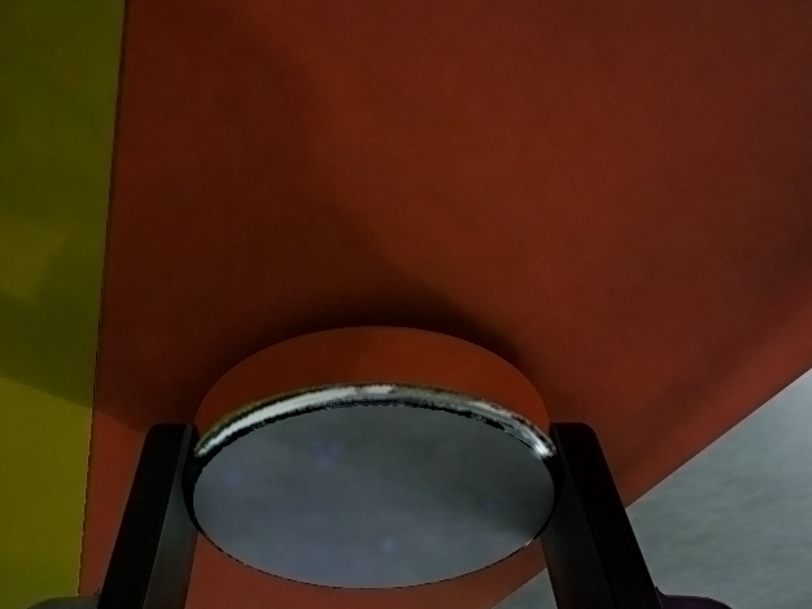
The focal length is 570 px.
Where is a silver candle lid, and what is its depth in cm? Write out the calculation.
Pixel: (440, 487)
Opposite edges: (185, 457), (561, 457)
Size in pixels = 561 - 185 = 376 px
Actual size ~ 5.6 cm
Distance = focal length * actual size / size in pixels = 570 * 5.6 / 376 = 8.5 cm
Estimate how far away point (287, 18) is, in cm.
6.4
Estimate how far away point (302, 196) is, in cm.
7.9
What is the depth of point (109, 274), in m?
0.088
